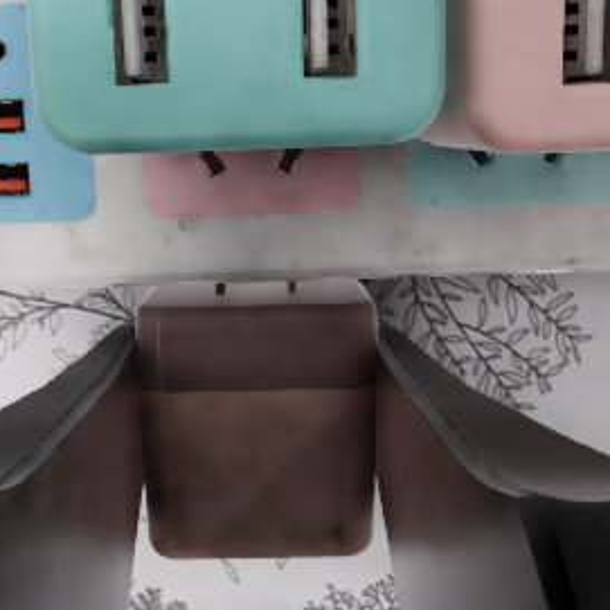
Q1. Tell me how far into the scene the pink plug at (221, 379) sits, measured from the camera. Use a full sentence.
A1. From where the picture was taken, the pink plug at (221, 379) is about 127 mm away.

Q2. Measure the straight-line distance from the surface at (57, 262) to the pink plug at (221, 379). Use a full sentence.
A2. A string stretched from the surface at (57, 262) to the pink plug at (221, 379) would measure 33 mm.

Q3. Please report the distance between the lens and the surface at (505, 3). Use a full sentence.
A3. Measured from the camera, the surface at (505, 3) is 69 mm away.

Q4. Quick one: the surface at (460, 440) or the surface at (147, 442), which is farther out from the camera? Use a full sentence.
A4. Of the surface at (147, 442) and the surface at (460, 440), the one sitting further away is the surface at (147, 442).

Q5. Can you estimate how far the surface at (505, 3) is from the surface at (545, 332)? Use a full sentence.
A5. The distance separating the surface at (545, 332) and the surface at (505, 3) is roughly 100 mm.

